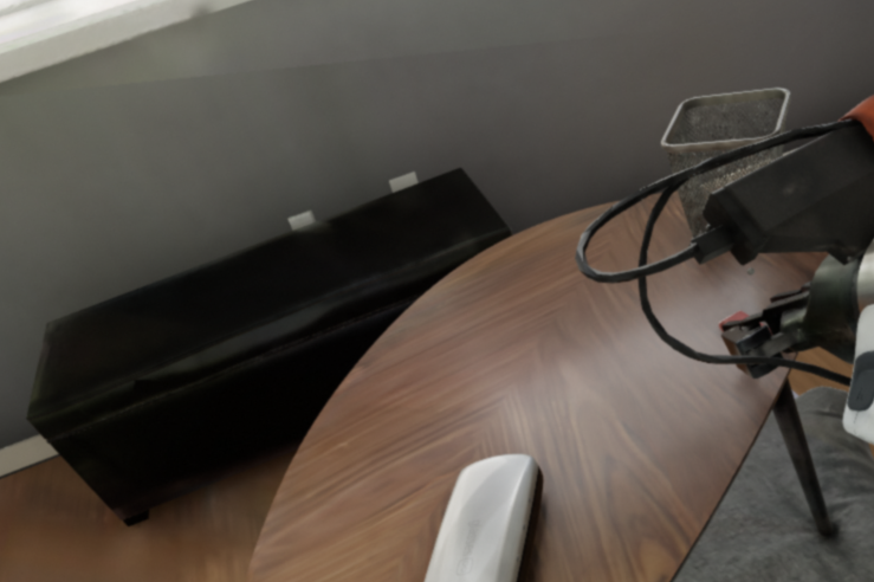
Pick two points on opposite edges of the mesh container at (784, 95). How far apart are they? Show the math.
Real span ≈ 12.0 cm
Opposite edges: (661, 144), (790, 95)
Apparent span = √((790 − 661)² + (144 − 95)²) = 138 px
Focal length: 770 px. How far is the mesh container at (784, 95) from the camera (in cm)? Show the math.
Depth = focal length × real span / apparent span = 770 × 12.0 / 138 = 67.0 cm
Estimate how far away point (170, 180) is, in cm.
200.9
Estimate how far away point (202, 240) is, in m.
2.129
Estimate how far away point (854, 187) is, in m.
0.396
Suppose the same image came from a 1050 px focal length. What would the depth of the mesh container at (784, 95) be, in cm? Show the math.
Depth = focal length × real span / apparent span = 1050 × 12.0 / 138 = 91.3 cm
